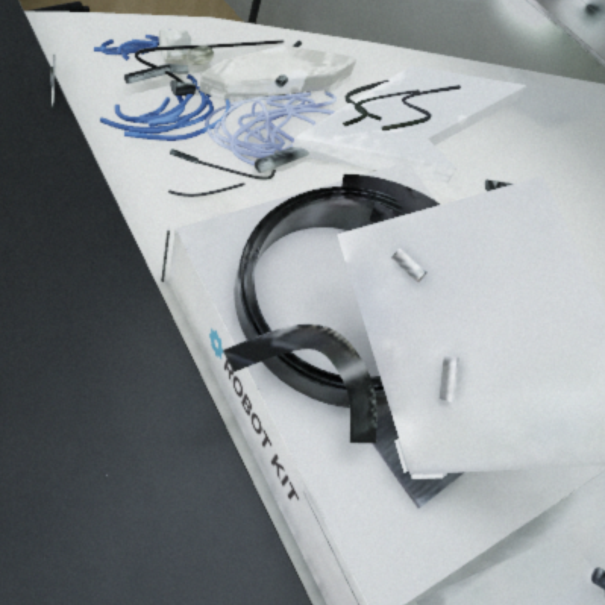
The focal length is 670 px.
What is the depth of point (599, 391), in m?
0.526
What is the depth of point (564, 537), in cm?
74.1
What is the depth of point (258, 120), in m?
0.975
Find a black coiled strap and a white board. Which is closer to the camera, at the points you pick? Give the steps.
Black coiled strap: pixel (323, 205), depth ≈ 72.5 cm
White board: pixel (532, 320), depth ≈ 55.3 cm
Comparison: 55.3 < 72.5
Closer to the camera: white board
